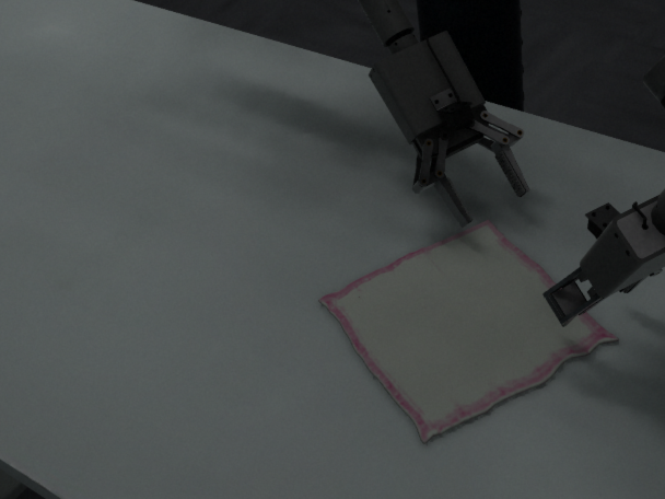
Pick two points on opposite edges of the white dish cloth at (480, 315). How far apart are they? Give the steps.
Physical size ≈ 22.0 cm
Edges: (371, 371), (551, 279)
Size in the image = √((551 − 371)² + (371 − 279)²) = 202 px
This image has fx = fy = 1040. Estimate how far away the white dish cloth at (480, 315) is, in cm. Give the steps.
Distance = focal length × physical size / size in the image = 1040 × 22.0 / 202 = 113.3 cm
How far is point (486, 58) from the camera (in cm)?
153.0
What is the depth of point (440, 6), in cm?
148.6
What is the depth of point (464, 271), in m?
1.129
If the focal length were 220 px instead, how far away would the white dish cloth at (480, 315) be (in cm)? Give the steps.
Distance = focal length × physical size / size in the image = 220 × 22.0 / 202 = 24.0 cm
